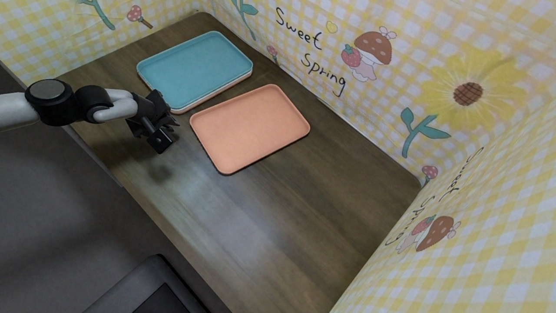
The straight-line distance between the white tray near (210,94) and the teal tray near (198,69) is 10.8 cm.
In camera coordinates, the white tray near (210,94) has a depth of 80.3 cm.
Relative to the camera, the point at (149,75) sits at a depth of 81.0 cm.
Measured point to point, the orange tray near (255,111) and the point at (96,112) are 42.6 cm apart.
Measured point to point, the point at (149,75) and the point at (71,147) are 100.9 cm apart.
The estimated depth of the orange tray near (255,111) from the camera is 82.2 cm.
